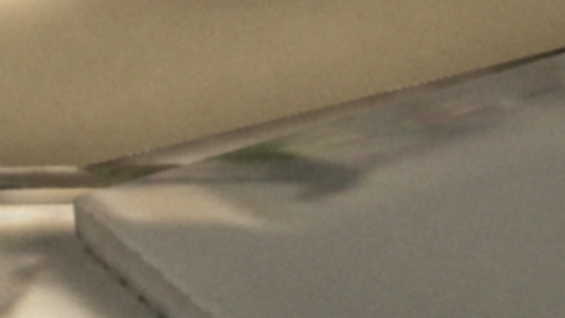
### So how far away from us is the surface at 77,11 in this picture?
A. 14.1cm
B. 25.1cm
A.

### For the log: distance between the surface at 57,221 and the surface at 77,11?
2.3cm

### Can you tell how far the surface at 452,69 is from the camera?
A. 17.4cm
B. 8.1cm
A.

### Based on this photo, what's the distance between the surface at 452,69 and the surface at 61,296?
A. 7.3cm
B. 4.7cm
A.

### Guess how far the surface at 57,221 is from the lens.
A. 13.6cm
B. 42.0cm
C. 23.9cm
A.

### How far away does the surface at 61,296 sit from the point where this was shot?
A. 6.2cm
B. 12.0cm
B.

